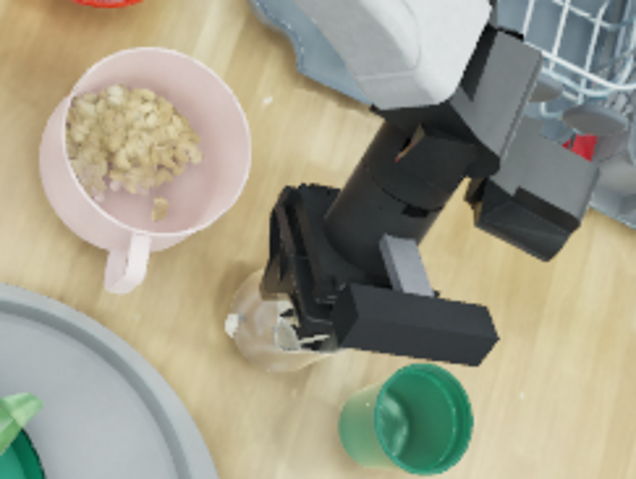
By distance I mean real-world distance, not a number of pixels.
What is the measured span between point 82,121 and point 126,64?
54 millimetres

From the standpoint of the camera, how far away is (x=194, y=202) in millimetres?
1032

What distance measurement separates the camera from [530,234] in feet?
2.704

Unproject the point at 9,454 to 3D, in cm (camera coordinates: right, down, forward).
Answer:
(-19.8, 13.7, 95.6)

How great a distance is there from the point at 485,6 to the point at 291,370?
0.383m

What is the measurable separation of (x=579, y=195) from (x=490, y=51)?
11.1cm

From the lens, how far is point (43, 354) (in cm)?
98.0

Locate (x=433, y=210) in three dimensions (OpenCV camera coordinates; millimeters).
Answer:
(66, -17, 842)

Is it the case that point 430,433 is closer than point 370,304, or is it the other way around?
point 370,304

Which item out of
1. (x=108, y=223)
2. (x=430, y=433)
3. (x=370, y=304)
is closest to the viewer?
(x=370, y=304)

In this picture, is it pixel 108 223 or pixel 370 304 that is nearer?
pixel 370 304

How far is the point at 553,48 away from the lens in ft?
3.737

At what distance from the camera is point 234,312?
102.9 cm

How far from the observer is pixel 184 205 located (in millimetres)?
1034

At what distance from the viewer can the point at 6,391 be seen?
0.966 meters

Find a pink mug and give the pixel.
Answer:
[223,150]

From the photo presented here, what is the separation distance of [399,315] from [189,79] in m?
0.277

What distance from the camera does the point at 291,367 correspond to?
1026 millimetres

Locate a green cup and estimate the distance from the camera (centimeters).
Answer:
(438, 427), 104.5 centimeters
